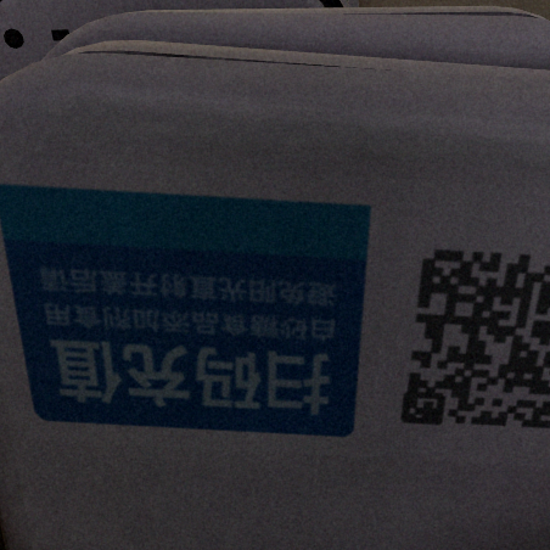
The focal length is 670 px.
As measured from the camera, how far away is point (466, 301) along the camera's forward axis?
47mm

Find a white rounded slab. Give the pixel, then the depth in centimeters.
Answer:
(231,388), 5.3 centimeters

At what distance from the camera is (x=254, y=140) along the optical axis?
4.3cm

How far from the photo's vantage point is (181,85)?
44 mm

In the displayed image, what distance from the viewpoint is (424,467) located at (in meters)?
0.055

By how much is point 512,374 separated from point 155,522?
0.109 ft

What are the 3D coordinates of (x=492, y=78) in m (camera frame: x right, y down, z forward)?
(0.015, -0.014, 0.044)

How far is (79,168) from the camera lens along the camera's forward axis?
1.79 inches

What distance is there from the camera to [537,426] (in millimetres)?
52

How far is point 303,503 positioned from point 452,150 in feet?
0.108

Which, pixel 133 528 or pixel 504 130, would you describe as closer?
pixel 504 130

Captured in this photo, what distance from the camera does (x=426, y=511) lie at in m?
0.057

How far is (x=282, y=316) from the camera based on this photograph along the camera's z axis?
0.162 feet

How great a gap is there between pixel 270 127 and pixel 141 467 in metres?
0.031

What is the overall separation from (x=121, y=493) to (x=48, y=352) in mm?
15

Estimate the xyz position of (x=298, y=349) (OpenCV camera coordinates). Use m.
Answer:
(0.002, 0.005, 0.051)
